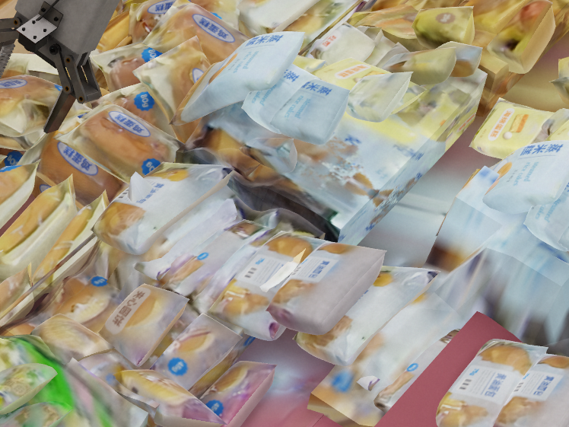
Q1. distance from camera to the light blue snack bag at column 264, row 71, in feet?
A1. Approximately 7.3ft

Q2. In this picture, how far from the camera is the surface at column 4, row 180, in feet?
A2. Approximately 7.9ft

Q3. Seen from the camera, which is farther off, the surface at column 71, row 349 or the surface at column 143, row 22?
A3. The surface at column 143, row 22

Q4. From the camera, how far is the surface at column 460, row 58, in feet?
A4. Approximately 7.9ft

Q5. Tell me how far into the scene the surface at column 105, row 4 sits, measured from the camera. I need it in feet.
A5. Approximately 7.2ft

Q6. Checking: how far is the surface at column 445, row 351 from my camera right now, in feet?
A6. Approximately 7.0ft

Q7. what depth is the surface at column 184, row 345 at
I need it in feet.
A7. Approximately 7.0ft

